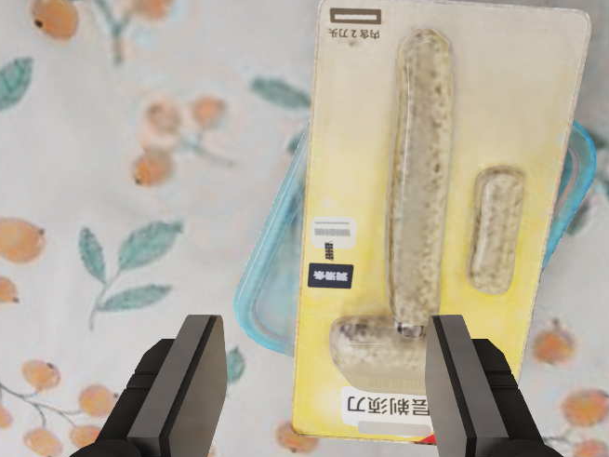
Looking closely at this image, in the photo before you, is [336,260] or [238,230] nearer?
[336,260]

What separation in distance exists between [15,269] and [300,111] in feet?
0.557

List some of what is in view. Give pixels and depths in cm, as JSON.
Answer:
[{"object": "yellow package", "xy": [450, 127], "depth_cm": 19.1}]

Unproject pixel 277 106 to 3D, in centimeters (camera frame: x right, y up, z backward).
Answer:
(-1.2, 5.7, -25.5)

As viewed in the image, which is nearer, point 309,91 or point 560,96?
point 560,96

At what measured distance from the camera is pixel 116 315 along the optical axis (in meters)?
0.308

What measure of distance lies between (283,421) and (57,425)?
0.129 metres

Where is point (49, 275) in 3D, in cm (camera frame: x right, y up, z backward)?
(-13.0, -2.3, -30.1)

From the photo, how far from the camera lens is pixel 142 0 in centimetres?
24.0

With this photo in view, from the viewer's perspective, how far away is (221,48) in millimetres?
246

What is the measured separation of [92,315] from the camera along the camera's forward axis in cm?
30.9

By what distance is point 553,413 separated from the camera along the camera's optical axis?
1.041 ft

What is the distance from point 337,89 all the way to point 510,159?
0.235 ft

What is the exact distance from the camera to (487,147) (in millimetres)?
205

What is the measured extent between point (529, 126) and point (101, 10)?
0.187 metres

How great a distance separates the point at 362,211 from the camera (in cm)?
21.9

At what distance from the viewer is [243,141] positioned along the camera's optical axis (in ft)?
0.865
